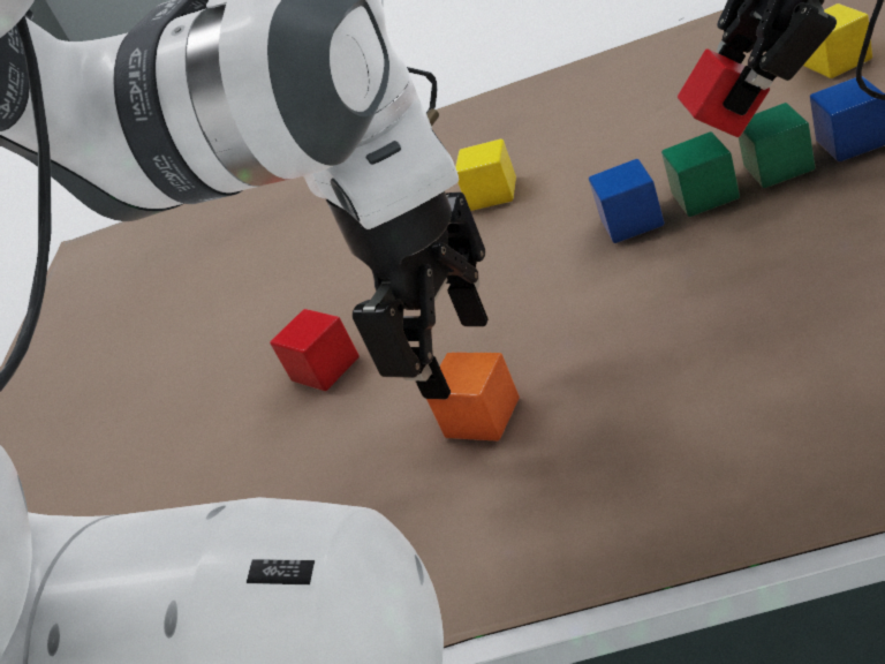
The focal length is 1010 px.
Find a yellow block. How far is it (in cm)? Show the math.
Pixel: (492, 182)
Edge pixels: (478, 144), (493, 204)
Size in pixels = √((493 - 478)² + (204 - 144)²) = 62 px
Physical size ≈ 6.6 cm
Depth = focal length · physical size / size in pixels = 1010 · 6.6 / 62 = 107.5 cm
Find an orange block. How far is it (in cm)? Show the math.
Pixel: (483, 413)
Edge pixels: (470, 438), (475, 352)
Size in pixels = √((475 - 470)² + (438 - 352)²) = 86 px
Physical size ≈ 6.6 cm
Depth = focal length · physical size / size in pixels = 1010 · 6.6 / 86 = 77.5 cm
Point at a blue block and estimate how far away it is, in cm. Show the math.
Pixel: (622, 220)
Edge pixels: (614, 167), (639, 233)
Size in pixels = √((639 - 614)² + (233 - 167)²) = 71 px
Physical size ≈ 6.5 cm
Depth = focal length · physical size / size in pixels = 1010 · 6.5 / 71 = 92.5 cm
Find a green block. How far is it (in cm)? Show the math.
Pixel: (788, 157)
Edge pixels: (763, 110), (789, 179)
Size in pixels = √((789 - 763)² + (179 - 110)²) = 74 px
Physical size ≈ 6.7 cm
Depth = focal length · physical size / size in pixels = 1010 · 6.7 / 74 = 91.4 cm
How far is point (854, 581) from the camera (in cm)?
59.7
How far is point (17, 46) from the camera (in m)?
0.462
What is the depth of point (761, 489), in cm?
64.7
